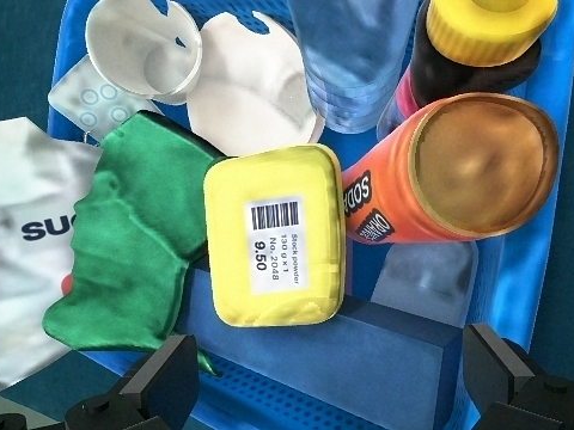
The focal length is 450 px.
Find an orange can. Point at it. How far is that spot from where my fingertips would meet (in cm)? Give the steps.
Where the fingertips would meet: at (331, 349), depth: about 15.0 cm
Orange can: at (505, 166), depth: about 15.8 cm
Forward = object depth - fingertip depth = 15.8 - 15.0 = 0.8 cm
Right of the fingertips: about 6.1 cm
Down from the fingertips: about -6.2 cm
Distance = sqrt(forward^2 + right^2 + down^2) = sqrt(0.8^2 + 6.1^2 + (-6.2)^2) = 8.7 cm
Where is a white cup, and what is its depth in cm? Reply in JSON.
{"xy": [142, 49], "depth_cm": 35.5}
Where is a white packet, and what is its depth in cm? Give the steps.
Pixel: (22, 244)
Edges: (20, 380), (39, 127)
Span in pixels = sqrt((39 - 20)^2 + (380 - 127)^2) = 254 px
Actual span: about 17.9 cm
Distance = focal length * actual span / span in pixels = 450 * 17.9 / 254 = 31.7 cm
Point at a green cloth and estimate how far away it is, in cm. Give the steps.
Pixel: (145, 179)
Edges: (107, 350), (171, 119)
Span in pixels = sqrt((171 - 107)^2 + (350 - 119)^2) = 240 px
Actual span: about 16.5 cm
Distance = focal length * actual span / span in pixels = 450 * 16.5 / 240 = 30.9 cm
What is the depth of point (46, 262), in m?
0.315
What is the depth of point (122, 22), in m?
0.320
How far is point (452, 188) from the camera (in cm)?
15.6
